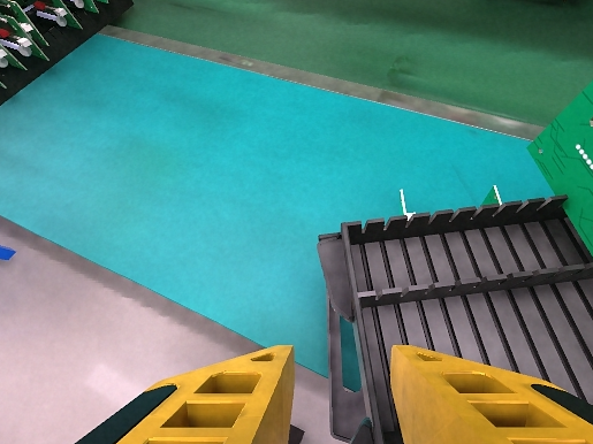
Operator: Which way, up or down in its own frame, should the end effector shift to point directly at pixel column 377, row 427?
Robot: Down.
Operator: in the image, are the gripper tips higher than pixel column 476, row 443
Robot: Yes.
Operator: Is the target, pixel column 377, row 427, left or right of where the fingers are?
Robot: Right.
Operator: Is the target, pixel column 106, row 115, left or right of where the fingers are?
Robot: Left.
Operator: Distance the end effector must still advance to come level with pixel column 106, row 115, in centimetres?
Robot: About 31.8 centimetres.
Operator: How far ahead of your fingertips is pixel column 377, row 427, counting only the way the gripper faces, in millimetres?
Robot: About 20 millimetres.
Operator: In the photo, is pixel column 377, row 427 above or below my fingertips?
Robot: Below.
